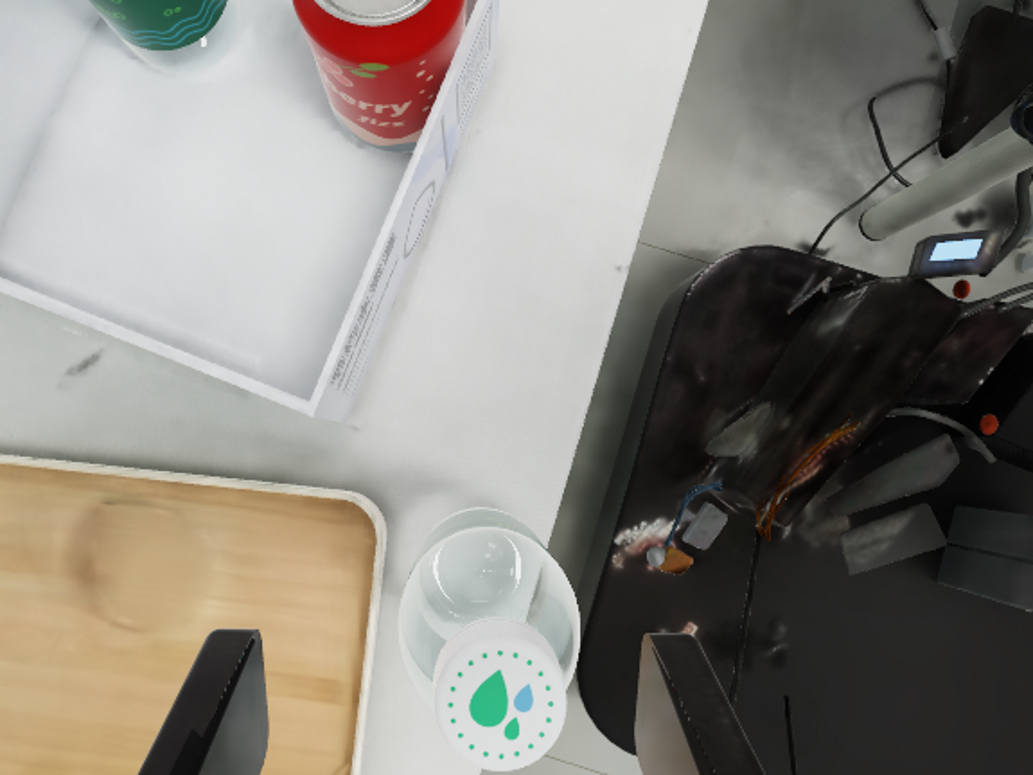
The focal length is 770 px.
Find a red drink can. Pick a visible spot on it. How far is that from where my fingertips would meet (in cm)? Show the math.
Where the fingertips would meet: pixel (453, 667), depth: about 11.8 cm
Red drink can: pixel (388, 27), depth: about 26.9 cm
Ahead = object depth - fingertip depth = 26.9 - 11.8 = 15.1 cm
Right of the fingertips: about -2.4 cm
Down from the fingertips: about -16.6 cm
Straight-line distance = sqrt(ahead^2 + right^2 + down^2) = sqrt(15.1^2 + (-2.4)^2 + (-16.6)^2) = 22.6 cm
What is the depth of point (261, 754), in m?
0.112
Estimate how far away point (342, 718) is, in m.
0.356
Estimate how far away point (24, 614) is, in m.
0.359
